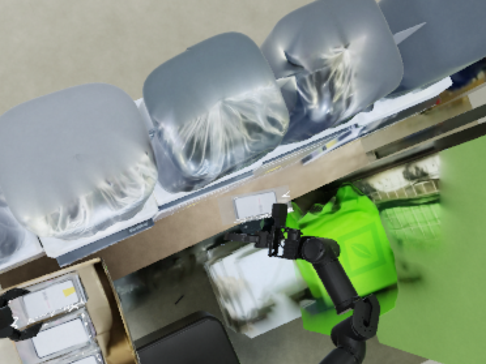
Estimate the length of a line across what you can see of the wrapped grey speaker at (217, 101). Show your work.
Physical size: about 28.6 cm
Endpoints: (191, 45), (247, 166)
Size in pixels = sqrt((247 - 191)^2 + (166 - 45)^2) = 133 px
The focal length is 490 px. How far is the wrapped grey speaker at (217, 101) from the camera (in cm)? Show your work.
Distance from the camera = focal length * physical size / size in pixels = 490 * 28.6 / 133 = 105.4 cm
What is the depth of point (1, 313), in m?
1.197
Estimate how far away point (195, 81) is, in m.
0.977
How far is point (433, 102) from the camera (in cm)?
149.2
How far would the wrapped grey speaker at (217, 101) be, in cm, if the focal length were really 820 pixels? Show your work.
Distance from the camera = focal length * physical size / size in pixels = 820 * 28.6 / 133 = 176.3 cm
